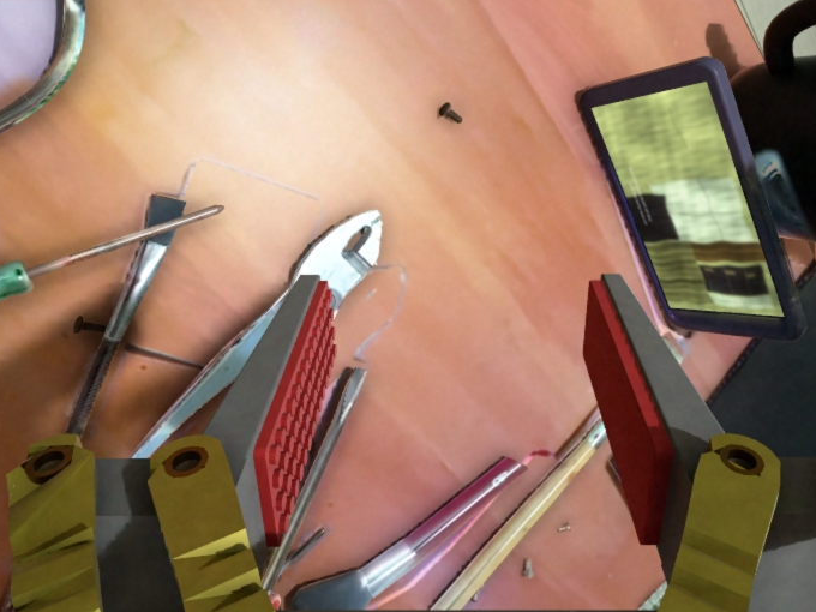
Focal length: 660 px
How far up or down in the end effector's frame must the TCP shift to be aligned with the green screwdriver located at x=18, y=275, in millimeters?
Go 31 mm down.

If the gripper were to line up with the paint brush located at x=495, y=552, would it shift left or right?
Pretty sure it's right.

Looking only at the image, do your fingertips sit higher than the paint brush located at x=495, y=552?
Yes.

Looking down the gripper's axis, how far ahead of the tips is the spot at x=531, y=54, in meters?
Roughly 0.223 m.

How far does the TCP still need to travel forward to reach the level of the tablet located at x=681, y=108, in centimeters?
17.9 cm more.

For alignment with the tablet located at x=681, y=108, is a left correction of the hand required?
No

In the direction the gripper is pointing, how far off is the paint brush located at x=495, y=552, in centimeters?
About 11.0 cm along the axis.

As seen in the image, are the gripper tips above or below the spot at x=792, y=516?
The gripper tips appear above the spot at x=792, y=516 in the image.

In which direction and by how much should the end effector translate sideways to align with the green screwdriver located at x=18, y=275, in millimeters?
163 mm left, more or less.

